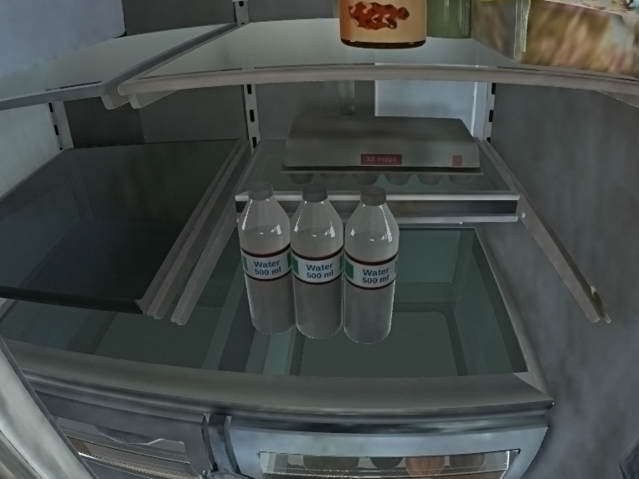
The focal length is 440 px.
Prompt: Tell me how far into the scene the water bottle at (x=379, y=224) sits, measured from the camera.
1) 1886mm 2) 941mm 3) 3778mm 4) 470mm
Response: 4

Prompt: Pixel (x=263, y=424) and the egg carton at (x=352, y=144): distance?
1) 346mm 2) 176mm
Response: 1

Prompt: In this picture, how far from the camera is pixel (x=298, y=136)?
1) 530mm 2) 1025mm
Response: 1

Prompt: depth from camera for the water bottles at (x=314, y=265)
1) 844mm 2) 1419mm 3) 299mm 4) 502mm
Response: 4

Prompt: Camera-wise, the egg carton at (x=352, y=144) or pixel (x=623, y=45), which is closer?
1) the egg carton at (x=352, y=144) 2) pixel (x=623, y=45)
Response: 2

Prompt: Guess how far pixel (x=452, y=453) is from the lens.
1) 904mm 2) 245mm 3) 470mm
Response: 3

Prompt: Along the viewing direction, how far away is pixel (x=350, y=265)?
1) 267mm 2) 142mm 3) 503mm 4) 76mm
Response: 3

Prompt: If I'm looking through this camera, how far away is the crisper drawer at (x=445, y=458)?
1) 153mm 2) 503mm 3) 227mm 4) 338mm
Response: 2

